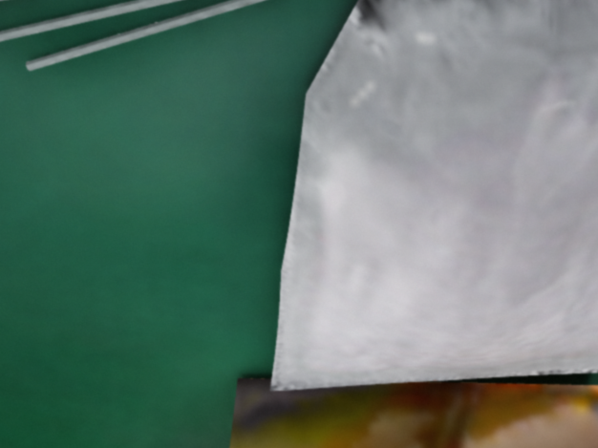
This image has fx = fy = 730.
Query: Which is the more faraway one, the thin grey rod seen at <167, 23> or pixel <438, 431>?
Result: pixel <438, 431>
Query: What is the distance between the camera and pixel <494, 154>?
Result: 161 mm
Query: Check the photo: how much farther is pixel <360, 354> than pixel <345, 148>?
Result: 75 mm
Query: Could you figure out which of pixel <426, 417> and pixel <399, 44> is farther away?
Result: pixel <426, 417>
Query: How far is pixel <360, 354> to the thin grey rod seen at <167, 23>?
Result: 135 mm
Query: Distance from pixel <426, 417> to pixel <494, 154>?
Result: 138 mm
